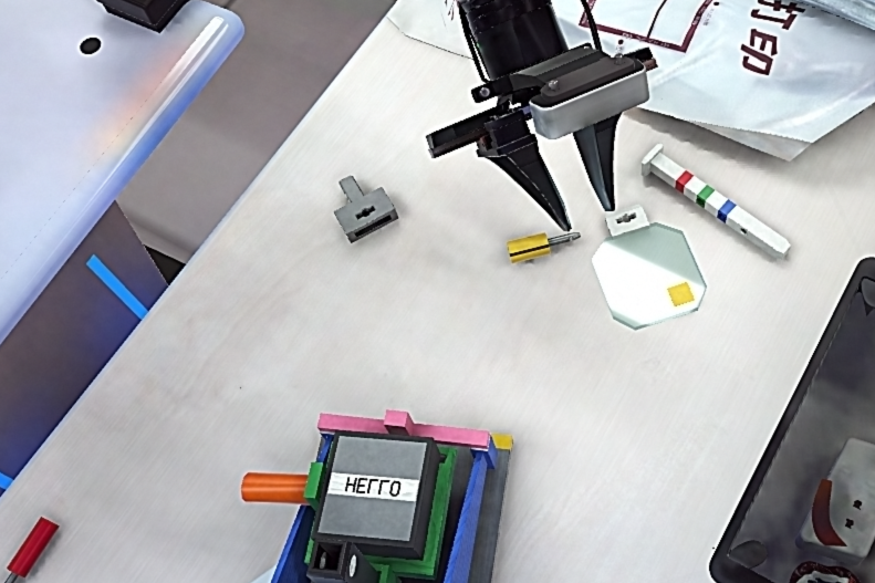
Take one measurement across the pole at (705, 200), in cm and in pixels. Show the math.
Real span ≈ 12.9 cm
Opposite edges: (646, 154), (781, 259)
Apparent span = √((781 − 646)² + (259 − 154)²) = 171 px
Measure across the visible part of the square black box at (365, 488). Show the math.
Real span ≈ 6.7 cm
Opposite edges: (324, 479), (432, 503)
Apparent span = √((432 − 324)² + (503 − 479)²) = 111 px
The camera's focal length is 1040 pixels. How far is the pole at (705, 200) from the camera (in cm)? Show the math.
Depth = focal length × real span ÷ apparent span = 1040 × 12.9 ÷ 171 = 78.5 cm
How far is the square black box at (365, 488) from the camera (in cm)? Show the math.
Depth = focal length × real span ÷ apparent span = 1040 × 6.7 ÷ 111 = 62.8 cm
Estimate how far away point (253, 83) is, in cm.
185.0
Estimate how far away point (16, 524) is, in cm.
72.0
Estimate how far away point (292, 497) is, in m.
0.63
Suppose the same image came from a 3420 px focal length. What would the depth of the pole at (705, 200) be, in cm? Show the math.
Depth = focal length × real span ÷ apparent span = 3420 × 12.9 ÷ 171 = 258.0 cm
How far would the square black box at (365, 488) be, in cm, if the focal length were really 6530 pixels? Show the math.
Depth = focal length × real span ÷ apparent span = 6530 × 6.7 ÷ 111 = 394.2 cm
